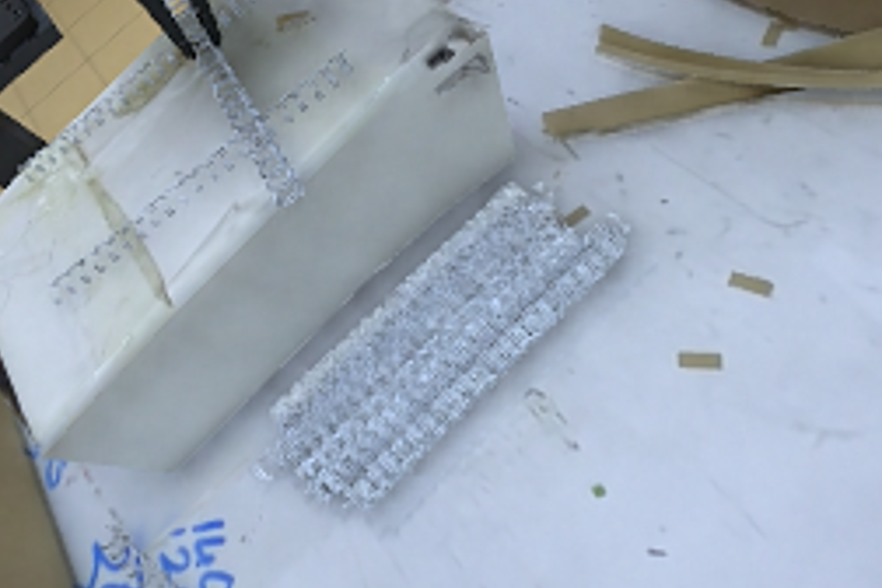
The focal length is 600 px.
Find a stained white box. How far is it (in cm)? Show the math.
Position in the image: (229, 323)
Edge pixels: (7, 401), (440, 0)
Size in the image = √((440 − 7)² + (401 − 0)²) = 590 px
True size ≈ 26.3 cm
Distance from the camera = focal length × true size / size in the image = 600 × 26.3 / 590 = 26.7 cm
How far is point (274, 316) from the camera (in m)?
0.303
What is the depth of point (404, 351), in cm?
30.4
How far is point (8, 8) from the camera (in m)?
0.435
